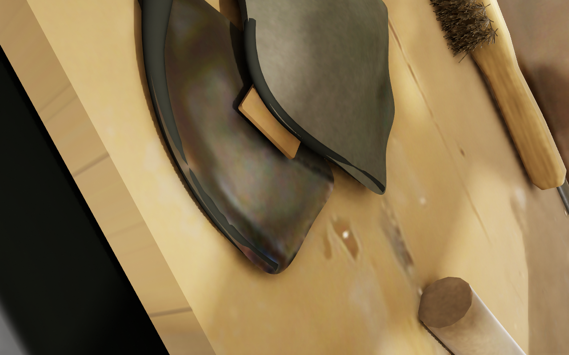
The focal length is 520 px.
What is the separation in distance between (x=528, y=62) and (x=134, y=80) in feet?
1.168

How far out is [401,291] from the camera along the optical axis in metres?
0.214

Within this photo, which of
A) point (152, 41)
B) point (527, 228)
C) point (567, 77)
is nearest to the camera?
point (152, 41)

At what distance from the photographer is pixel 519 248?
31.8 cm

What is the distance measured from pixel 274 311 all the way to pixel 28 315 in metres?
0.073

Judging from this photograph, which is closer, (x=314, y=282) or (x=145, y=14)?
(x=145, y=14)

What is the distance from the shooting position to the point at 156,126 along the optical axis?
0.484ft

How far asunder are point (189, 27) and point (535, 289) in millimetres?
272

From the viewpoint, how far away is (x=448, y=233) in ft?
0.843

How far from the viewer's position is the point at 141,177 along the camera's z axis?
0.458ft

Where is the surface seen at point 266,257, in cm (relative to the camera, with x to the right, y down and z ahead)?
(-0.6, 2.4, 15.4)

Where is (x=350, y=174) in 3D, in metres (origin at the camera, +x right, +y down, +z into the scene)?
(0.024, -0.001, 0.186)

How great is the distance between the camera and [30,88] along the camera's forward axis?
0.472ft

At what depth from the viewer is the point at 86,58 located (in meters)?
0.137

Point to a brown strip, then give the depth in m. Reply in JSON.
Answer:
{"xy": [290, 143], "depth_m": 0.166}

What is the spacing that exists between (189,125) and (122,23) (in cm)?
3.6

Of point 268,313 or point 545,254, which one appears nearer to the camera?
point 268,313

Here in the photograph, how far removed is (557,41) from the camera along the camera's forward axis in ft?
1.287

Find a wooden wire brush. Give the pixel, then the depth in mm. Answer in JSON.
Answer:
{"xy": [502, 77], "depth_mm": 338}
